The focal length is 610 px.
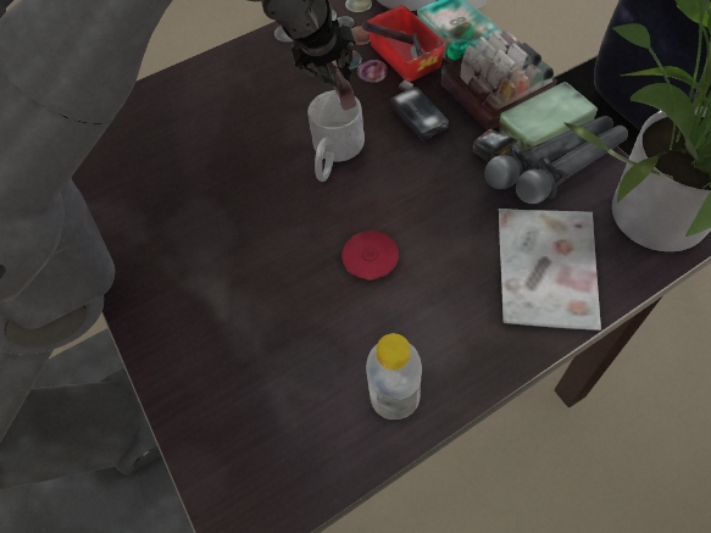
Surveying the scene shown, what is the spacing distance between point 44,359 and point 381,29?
80.5 cm

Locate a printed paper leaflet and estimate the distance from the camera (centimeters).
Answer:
[537,290], 90.4 centimeters

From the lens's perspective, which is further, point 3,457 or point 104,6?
point 3,457

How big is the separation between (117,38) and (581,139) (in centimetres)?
83.6

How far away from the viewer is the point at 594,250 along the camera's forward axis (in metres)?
0.934

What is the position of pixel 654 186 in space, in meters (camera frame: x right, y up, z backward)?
(0.409, 0.110, -0.831)

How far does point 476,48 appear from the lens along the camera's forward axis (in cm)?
110.6

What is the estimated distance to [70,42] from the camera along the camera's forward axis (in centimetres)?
36.3

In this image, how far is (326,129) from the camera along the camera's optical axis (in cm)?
100.1

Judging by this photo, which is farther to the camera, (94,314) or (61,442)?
(61,442)

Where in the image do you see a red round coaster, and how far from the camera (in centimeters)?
(373, 264), 94.7 centimeters

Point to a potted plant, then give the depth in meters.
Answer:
(668, 214), 0.848 meters

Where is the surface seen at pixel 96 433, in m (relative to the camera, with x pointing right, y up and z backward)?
(-0.496, -0.321, -1.167)

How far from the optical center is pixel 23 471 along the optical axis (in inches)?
42.03

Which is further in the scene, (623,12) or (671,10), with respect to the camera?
(623,12)

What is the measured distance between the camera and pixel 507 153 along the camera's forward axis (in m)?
1.033

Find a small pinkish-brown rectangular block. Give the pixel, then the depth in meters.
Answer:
(346, 90), 0.971 meters

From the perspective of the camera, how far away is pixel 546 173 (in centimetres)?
96.1

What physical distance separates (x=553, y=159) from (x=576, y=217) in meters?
0.112

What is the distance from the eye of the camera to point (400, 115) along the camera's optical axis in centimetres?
110.6

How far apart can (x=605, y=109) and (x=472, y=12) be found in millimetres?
502
